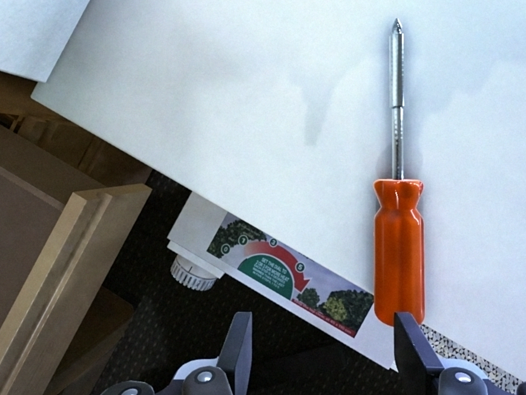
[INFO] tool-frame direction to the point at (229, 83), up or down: up
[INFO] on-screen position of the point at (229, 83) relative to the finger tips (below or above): above
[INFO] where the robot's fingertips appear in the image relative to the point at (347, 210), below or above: below
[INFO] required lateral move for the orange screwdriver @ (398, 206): right
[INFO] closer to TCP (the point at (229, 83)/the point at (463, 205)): the point at (463, 205)
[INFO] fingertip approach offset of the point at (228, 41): 9.9 centimeters
